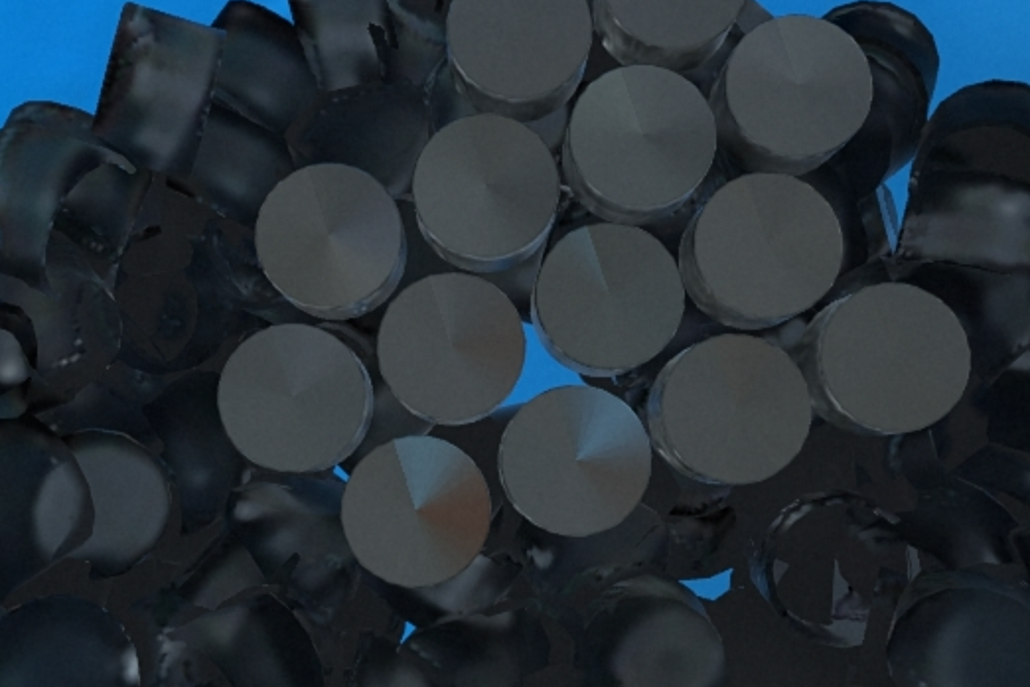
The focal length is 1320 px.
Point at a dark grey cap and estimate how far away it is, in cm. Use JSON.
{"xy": [614, 314], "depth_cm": 24.5}
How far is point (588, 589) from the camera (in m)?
0.27
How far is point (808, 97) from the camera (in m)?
0.25
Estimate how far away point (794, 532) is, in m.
0.27
